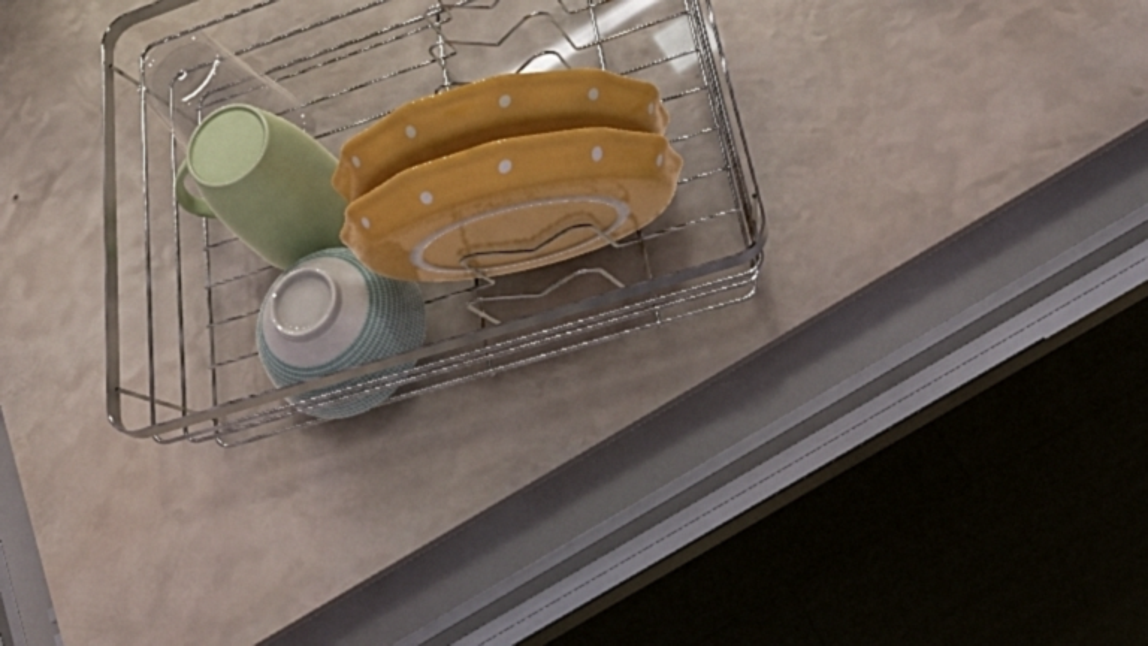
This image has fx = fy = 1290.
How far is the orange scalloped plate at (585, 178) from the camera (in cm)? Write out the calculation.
Real span ≈ 18.8 cm
Opposite edges: (348, 247), (679, 156)
Span in pixels = √((679 − 348)² + (247 − 156)²) = 343 px
Depth = focal length × real span / span in pixels = 1290 × 18.8 / 343 = 70.7 cm
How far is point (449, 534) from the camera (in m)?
0.796
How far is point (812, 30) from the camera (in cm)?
83.7
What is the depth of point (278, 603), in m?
0.807
